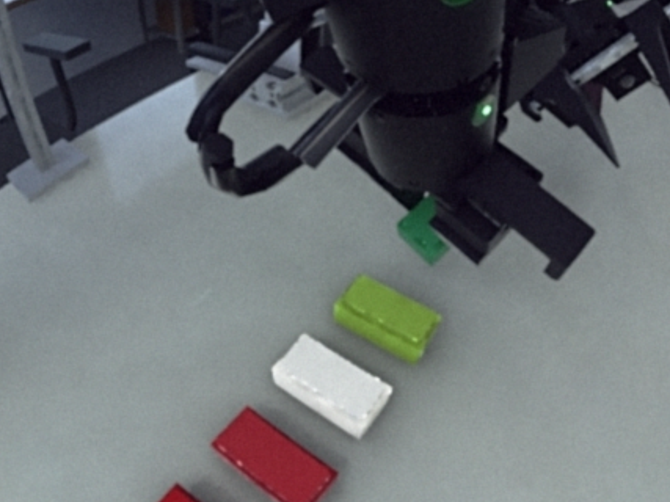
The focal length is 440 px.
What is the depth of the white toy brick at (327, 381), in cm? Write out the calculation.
Physical size ≈ 6.4 cm
Endpoints: (285, 354), (377, 415)
Size in the image = √((377 − 285)² + (415 − 354)²) = 110 px
Depth = focal length × physical size ÷ size in the image = 440 × 6.4 ÷ 110 = 25.6 cm
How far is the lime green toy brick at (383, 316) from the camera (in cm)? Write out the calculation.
Physical size ≈ 6.3 cm
Endpoints: (343, 294), (429, 341)
Size in the image = √((429 − 343)² + (341 − 294)²) = 98 px
Depth = focal length × physical size ÷ size in the image = 440 × 6.3 ÷ 98 = 28.3 cm
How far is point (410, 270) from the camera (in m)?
0.333
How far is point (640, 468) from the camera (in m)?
0.222
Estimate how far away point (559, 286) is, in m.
0.331
